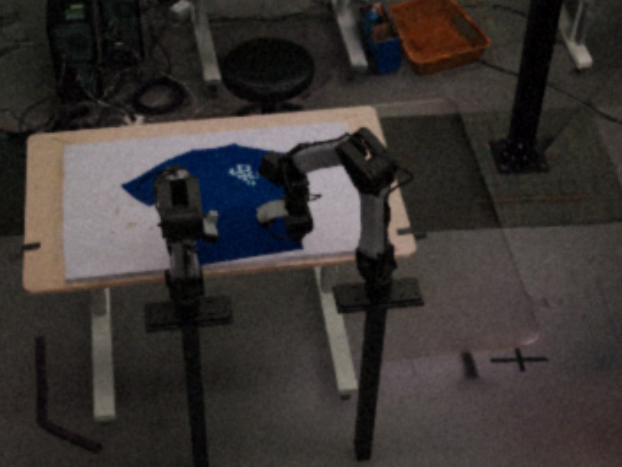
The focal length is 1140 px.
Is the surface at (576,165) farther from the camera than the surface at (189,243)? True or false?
true

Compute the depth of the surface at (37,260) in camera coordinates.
roughly 2.88m

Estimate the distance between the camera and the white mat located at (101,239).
roughly 2.91m

